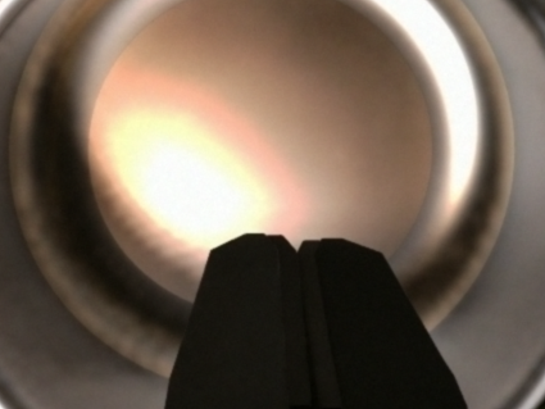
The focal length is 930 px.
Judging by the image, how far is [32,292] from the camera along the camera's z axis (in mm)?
201

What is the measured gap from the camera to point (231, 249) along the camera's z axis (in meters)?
0.13

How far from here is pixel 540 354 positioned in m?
0.17

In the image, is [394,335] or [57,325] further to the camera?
[57,325]

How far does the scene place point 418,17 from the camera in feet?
0.66

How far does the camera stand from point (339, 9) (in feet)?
0.66

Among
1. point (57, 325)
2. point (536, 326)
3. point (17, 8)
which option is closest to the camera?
point (17, 8)

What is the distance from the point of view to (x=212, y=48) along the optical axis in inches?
8.03

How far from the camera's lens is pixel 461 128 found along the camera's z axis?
0.692ft

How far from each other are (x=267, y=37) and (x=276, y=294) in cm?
9.6

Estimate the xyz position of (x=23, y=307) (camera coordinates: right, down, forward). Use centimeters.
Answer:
(-5.2, 2.2, 19.4)

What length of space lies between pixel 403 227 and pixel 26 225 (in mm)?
87

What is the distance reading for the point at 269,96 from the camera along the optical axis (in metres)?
0.21

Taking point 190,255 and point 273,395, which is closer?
point 273,395

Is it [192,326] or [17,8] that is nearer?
[192,326]

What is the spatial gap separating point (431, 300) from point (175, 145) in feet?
0.23

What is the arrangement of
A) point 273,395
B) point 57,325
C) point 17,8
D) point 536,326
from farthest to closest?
point 57,325 > point 536,326 > point 17,8 > point 273,395

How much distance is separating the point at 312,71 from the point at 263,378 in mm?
110

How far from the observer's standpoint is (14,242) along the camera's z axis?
0.657 ft

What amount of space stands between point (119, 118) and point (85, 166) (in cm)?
1.4

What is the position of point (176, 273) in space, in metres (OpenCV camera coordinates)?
(-0.023, 0.016, 0.221)

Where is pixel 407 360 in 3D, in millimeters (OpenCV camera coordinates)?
(16, 19, 112)
